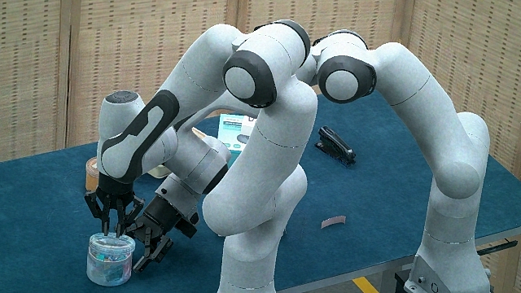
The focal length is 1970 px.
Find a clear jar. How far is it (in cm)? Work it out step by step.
Pixel: (95, 273)
Opposite edges: (87, 264), (130, 271)
Size in pixels = sqrt((130 - 87)^2 + (271 - 264)^2) = 44 px
Actual size: about 9.6 cm
Depth = focal length * actual size / size in pixels = 1970 * 9.6 / 44 = 429.8 cm
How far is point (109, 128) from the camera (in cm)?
410.5
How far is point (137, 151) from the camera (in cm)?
398.0
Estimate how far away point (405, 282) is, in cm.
438.5
